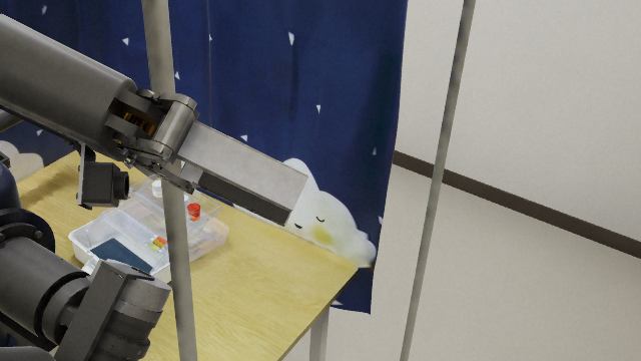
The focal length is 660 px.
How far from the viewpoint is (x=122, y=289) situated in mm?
807

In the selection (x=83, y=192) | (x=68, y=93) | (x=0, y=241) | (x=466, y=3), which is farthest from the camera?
(x=466, y=3)

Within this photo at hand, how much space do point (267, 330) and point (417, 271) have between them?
0.45 meters

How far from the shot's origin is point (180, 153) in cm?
34.8

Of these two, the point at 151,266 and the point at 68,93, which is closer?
the point at 68,93

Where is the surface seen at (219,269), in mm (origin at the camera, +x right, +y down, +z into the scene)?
(-254, 224, 1675)

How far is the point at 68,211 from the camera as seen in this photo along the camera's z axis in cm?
183.5

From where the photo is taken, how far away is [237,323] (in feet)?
5.02

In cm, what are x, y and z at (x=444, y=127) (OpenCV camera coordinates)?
(27.9, -11.9, 149.8)

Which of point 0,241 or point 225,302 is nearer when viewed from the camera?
point 0,241

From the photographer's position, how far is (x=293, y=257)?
5.662 feet

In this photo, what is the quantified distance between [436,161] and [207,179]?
1174mm

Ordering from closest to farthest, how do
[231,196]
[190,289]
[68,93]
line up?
[68,93] → [231,196] → [190,289]

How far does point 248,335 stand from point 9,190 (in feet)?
2.30

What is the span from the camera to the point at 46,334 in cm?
85.9

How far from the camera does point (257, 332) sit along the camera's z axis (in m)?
1.51

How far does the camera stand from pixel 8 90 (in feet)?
1.16

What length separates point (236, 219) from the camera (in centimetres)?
184.3

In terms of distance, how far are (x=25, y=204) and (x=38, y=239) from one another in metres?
0.97

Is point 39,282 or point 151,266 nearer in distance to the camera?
point 39,282

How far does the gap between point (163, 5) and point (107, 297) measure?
1.218 feet

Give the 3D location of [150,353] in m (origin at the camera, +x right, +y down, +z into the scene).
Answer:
(-0.370, 0.376, 1.446)

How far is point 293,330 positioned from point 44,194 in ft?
2.86
